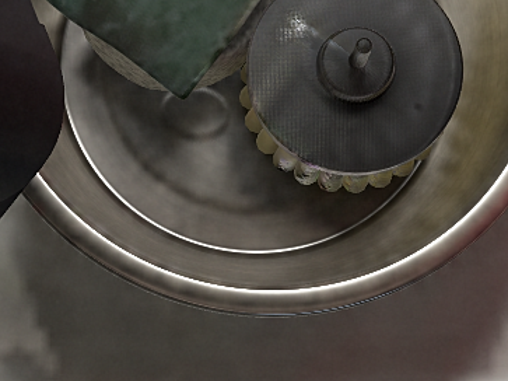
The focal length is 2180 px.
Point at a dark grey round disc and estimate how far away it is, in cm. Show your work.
Location: (351, 48)
Edge pixels: (253, 30), (446, 127)
Size in the image = √((446 - 253)² + (127 - 30)²) = 216 px
True size ≈ 9.1 cm
Distance from the camera = focal length · true size / size in the image = 2180 · 9.1 / 216 = 91.8 cm
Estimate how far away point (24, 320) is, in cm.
94.9
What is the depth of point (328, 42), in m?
0.924
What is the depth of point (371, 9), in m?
0.936
